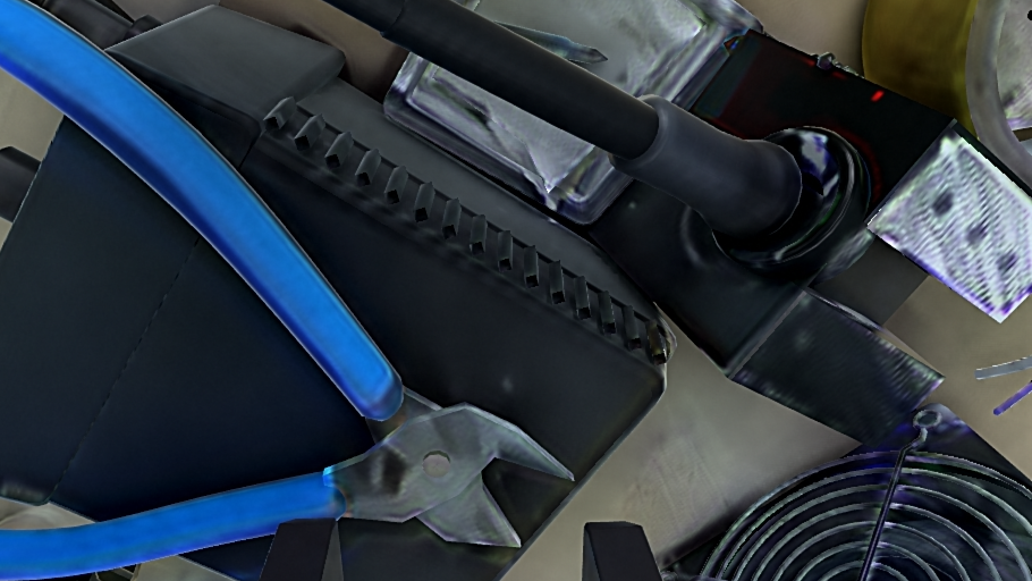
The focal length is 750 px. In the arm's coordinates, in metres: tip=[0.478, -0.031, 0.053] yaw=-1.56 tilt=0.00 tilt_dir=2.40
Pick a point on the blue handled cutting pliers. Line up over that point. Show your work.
Blue handled cutting pliers: pixel (409, 457)
Where the gripper would land: (460, 414)
Error right in the image ≈ -0.011 m
Error up in the image ≈ -0.011 m
Image right, in the arm's axes = (cos(yaw), sin(yaw)) = (cos(-1.56), sin(-1.56)) = (0.011, -1.000)
Image up, in the arm's axes = (-sin(yaw), cos(yaw)) = (1.000, 0.011)
Move = error right × image right + error up × image up = -0.011 × (0.011, -1.000) + (-0.011) × (1.000, 0.011) = (-0.011, 0.011) m
Goal = tip + move = (0.478, -0.031) + (-0.011, 0.011) = (0.467, -0.020) m
Distance to move = √((-0.011)² + 0.011²) = 0.016 m
Already lined up (within 0.02 m)? 0.016 < 0.02, so yes
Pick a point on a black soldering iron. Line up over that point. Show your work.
Black soldering iron: pixel (718, 184)
Where the gripper would land: (460, 414)
Error right in the image ≈ 0.053 m
Error up in the image ≈ 0.043 m
Image right, in the arm's axes = (cos(yaw), sin(yaw)) = (cos(-1.56), sin(-1.56)) = (0.011, -1.000)
Image up, in the arm's axes = (-sin(yaw), cos(yaw)) = (1.000, 0.011)
Move = error right × image right + error up × image up = 0.053 × (0.011, -1.000) + 0.043 × (1.000, 0.011) = (0.044, -0.053) m
Goal = tip + move = (0.478, -0.031) + (0.044, -0.053) = (0.522, -0.084) m
Distance to move = √(0.044² + (-0.053)²) = 0.069 m
Already lined up (within 0.02 m)? 0.069 ≥ 0.02, so no
